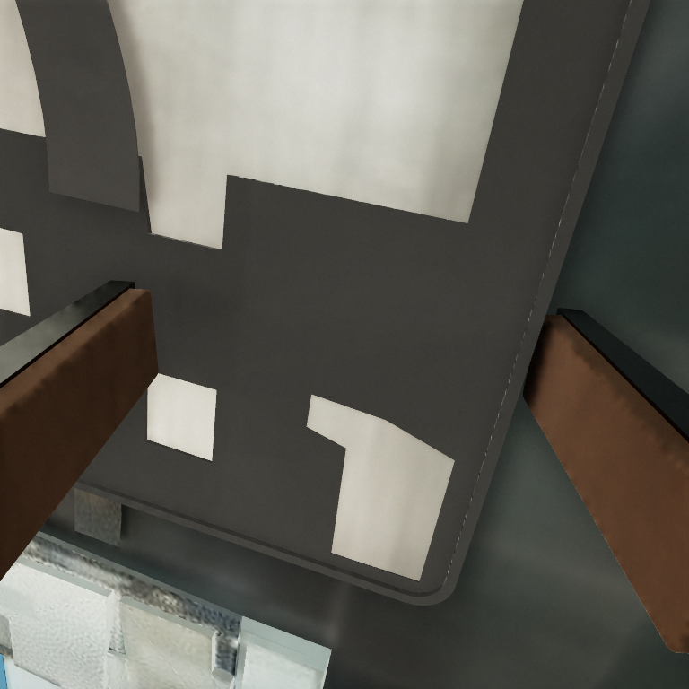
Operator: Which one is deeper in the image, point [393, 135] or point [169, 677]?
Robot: Point [169, 677].
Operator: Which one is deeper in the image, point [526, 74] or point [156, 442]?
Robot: Point [156, 442].
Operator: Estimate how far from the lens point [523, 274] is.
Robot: 7.6cm.
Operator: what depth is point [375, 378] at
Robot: 8.8cm.
